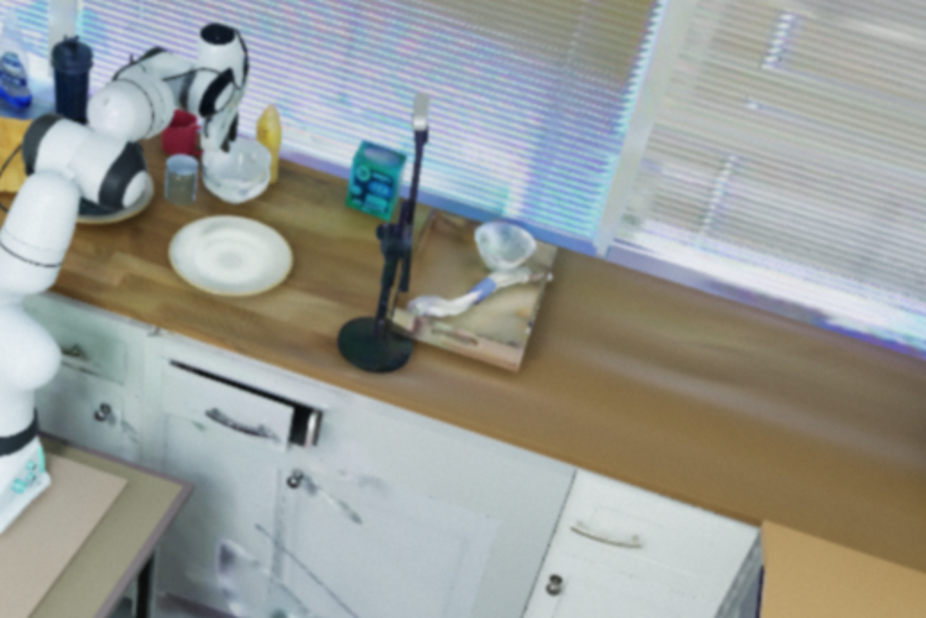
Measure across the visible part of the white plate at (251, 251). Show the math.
Real size ~ 25.9 cm
Edge pixels: (168, 255), (291, 255)
Apparent size = 291 - 168 = 123 px
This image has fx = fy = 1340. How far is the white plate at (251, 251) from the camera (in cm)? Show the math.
Depth = focal length * real size / apparent size = 1340 * 25.9 / 123 = 282.2 cm
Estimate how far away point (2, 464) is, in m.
2.368
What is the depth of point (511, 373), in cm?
270.9
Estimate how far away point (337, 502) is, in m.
2.805
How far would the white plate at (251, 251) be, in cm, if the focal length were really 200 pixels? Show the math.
Depth = focal length * real size / apparent size = 200 * 25.9 / 123 = 42.1 cm
